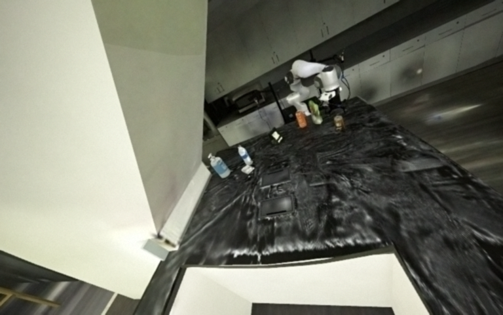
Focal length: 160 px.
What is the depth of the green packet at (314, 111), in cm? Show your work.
Actual size ≈ 21.7 cm
Opposite edges: (311, 100), (318, 124)
Size in pixels = √((318 - 311)² + (124 - 100)²) = 25 px
Depth = focal length · actual size / size in pixels = 160 · 21.7 / 25 = 138.9 cm
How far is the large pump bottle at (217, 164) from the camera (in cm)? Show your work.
Actual size ≈ 26.3 cm
Opposite edges: (209, 153), (227, 176)
Size in pixels = √((227 - 209)² + (176 - 153)²) = 29 px
Depth = focal length · actual size / size in pixels = 160 · 26.3 / 29 = 145.1 cm
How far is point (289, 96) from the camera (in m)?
1.698
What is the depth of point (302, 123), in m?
1.463
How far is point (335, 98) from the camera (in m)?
1.053
